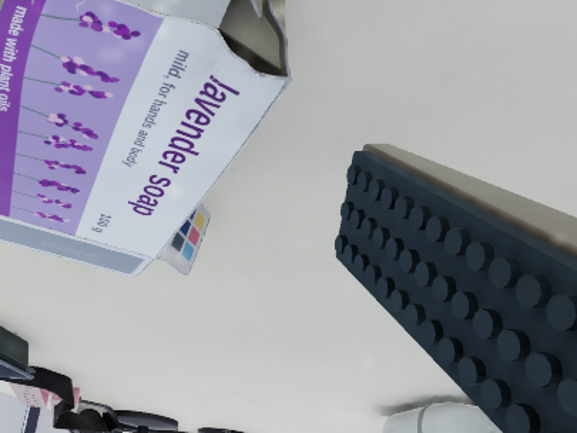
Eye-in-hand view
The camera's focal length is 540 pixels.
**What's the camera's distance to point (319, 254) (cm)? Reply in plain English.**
It's about 25.0 cm away.

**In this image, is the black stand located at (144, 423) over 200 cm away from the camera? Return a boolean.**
False

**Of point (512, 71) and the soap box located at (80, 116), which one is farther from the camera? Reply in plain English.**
Point (512, 71) is further.

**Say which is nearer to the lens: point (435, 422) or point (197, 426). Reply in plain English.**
Pretty sure it's point (435, 422).

